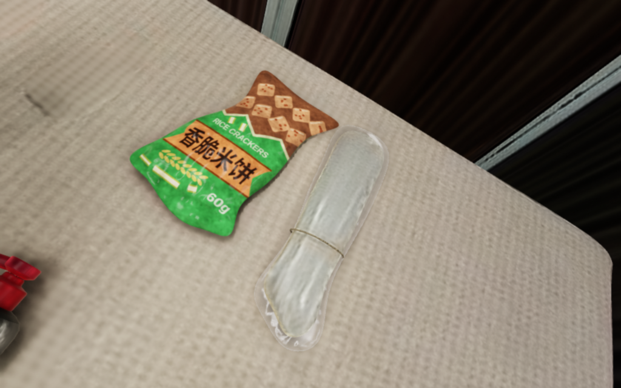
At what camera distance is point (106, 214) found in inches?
11.77

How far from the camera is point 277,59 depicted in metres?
0.431

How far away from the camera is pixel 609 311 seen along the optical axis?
0.413 metres

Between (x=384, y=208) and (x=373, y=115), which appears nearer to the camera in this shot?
(x=384, y=208)

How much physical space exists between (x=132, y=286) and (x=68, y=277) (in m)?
0.046

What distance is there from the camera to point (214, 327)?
0.937 ft

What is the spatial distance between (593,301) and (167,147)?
0.491 meters

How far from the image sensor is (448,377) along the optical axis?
1.059 ft

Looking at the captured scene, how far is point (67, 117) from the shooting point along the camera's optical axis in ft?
1.067

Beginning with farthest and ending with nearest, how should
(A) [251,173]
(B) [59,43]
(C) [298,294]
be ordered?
(B) [59,43] > (A) [251,173] > (C) [298,294]

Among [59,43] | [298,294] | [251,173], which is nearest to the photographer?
[298,294]

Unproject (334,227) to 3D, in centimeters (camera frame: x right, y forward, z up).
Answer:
(2.2, 33.2, -3.1)

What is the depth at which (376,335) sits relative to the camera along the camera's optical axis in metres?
0.320

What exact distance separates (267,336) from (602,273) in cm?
41.5

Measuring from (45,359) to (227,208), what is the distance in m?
0.164

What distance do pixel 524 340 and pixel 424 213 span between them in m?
0.161

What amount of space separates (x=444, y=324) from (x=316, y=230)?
156 mm

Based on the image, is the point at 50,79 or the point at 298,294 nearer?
the point at 298,294

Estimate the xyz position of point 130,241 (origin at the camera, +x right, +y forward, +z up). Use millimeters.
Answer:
(-150, 295, -39)

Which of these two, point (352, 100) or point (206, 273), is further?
point (352, 100)

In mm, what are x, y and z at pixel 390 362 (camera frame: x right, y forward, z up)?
(70, 313, -149)

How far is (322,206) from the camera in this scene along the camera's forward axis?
0.340m

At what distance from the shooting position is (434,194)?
41.1 cm
